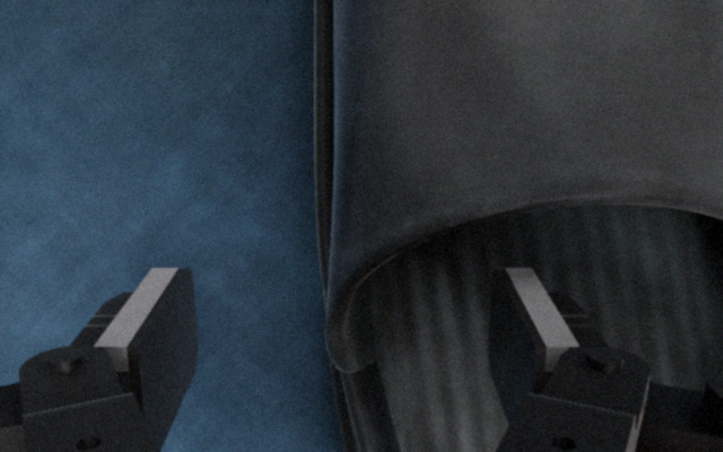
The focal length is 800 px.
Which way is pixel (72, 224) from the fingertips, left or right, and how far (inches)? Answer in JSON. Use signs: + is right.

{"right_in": -2.6}

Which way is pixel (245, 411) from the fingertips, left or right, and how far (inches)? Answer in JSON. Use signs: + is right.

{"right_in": -1.0}

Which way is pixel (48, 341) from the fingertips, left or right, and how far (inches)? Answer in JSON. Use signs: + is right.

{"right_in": -2.9}

